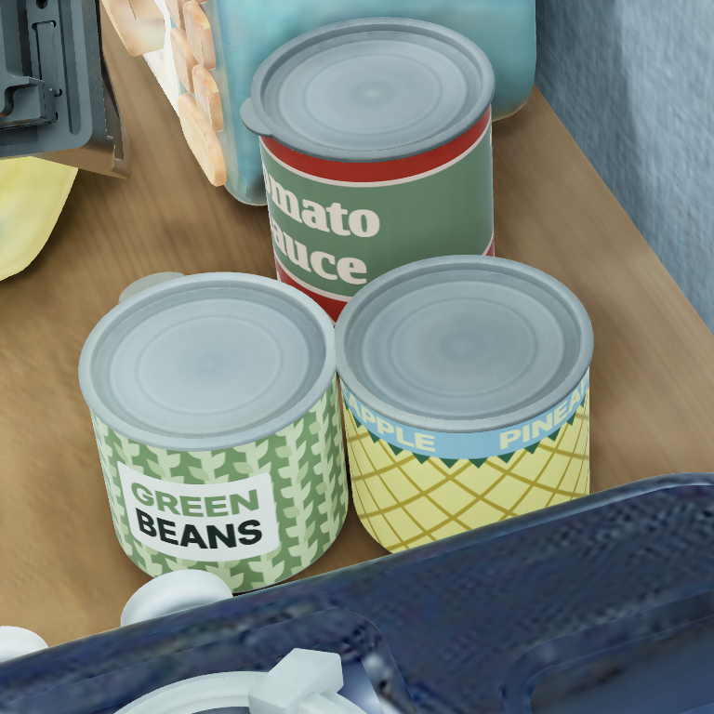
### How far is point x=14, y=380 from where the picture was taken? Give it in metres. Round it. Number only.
0.63

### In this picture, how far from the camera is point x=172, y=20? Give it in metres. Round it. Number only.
0.67

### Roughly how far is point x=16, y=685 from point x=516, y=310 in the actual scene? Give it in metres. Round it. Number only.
0.16

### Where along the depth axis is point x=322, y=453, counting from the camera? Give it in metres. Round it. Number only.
0.55

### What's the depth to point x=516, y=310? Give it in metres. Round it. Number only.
0.56

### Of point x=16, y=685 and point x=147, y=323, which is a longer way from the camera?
point x=147, y=323

